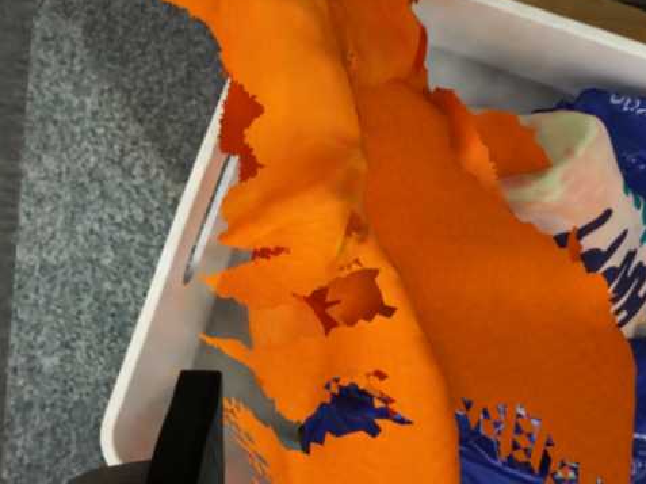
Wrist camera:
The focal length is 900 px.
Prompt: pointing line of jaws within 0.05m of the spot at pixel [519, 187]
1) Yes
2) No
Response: 2) No

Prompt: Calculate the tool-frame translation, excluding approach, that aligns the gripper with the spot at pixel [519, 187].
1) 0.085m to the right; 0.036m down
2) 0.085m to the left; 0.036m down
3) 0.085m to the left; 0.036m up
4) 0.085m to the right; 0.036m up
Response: 1) 0.085m to the right; 0.036m down

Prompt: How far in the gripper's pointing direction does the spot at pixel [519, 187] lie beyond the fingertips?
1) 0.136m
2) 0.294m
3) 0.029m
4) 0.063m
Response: 2) 0.294m

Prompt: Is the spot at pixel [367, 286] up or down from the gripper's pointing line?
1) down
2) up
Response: 1) down

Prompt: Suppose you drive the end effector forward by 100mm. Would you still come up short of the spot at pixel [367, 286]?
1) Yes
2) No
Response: 1) Yes

